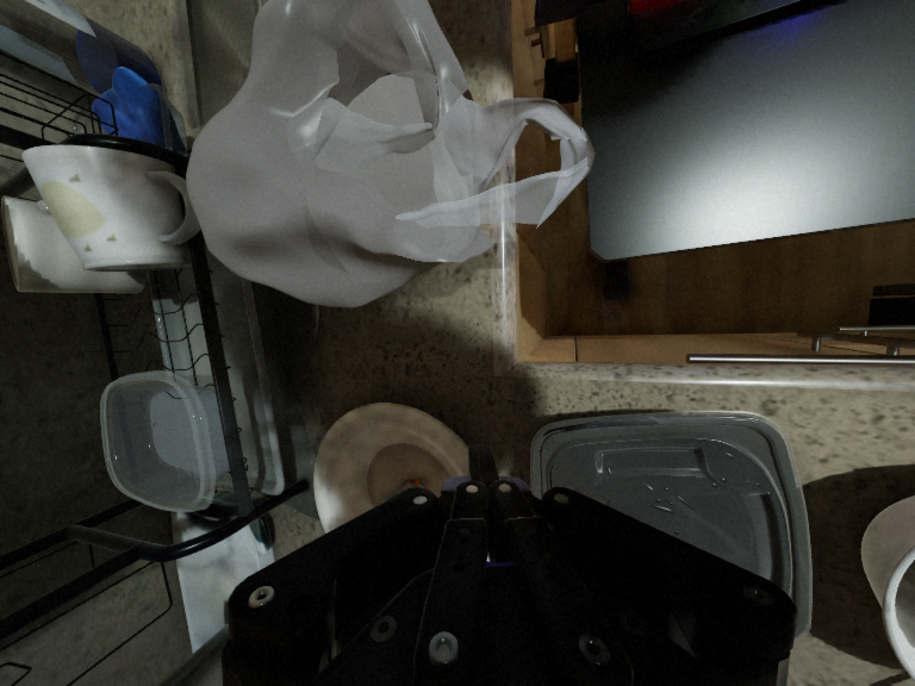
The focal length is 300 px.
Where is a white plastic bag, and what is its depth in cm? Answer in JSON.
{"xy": [411, 182], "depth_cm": 31.5}
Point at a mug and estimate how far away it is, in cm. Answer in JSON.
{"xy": [88, 209], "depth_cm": 27.1}
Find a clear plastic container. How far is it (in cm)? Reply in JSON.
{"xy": [182, 493], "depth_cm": 36.6}
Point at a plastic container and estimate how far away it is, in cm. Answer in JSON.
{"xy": [626, 419], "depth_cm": 21.2}
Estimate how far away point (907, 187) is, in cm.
20.3
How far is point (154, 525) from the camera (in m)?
0.51
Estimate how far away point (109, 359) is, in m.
0.42
